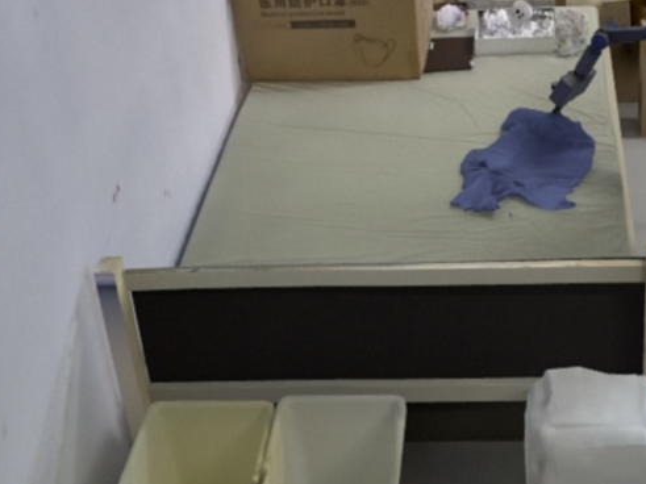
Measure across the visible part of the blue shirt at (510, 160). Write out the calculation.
Physical size ~ 36.9 cm
Edges: (465, 156), (590, 169)
Size in the image = sqrt((590 - 465)**2 + (169 - 156)**2) = 126 px
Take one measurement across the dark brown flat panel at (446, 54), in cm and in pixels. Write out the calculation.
Physical size ~ 15.9 cm
Edges: (427, 55), (473, 53)
Size in the image = sqrt((473 - 427)**2 + (55 - 53)**2) = 46 px
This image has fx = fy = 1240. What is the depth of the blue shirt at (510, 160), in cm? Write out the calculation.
Depth = focal length * physical size / size in the image = 1240 * 36.9 / 126 = 363.1 cm
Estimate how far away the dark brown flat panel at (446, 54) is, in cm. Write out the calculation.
Depth = focal length * physical size / size in the image = 1240 * 15.9 / 46 = 428.6 cm
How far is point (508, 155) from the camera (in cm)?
363.2
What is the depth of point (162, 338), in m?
2.800
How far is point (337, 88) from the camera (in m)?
4.122
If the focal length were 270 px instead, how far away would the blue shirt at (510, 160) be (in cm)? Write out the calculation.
Depth = focal length * physical size / size in the image = 270 * 36.9 / 126 = 79.1 cm
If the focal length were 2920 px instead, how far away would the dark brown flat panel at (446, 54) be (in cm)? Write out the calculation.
Depth = focal length * physical size / size in the image = 2920 * 15.9 / 46 = 1009.3 cm
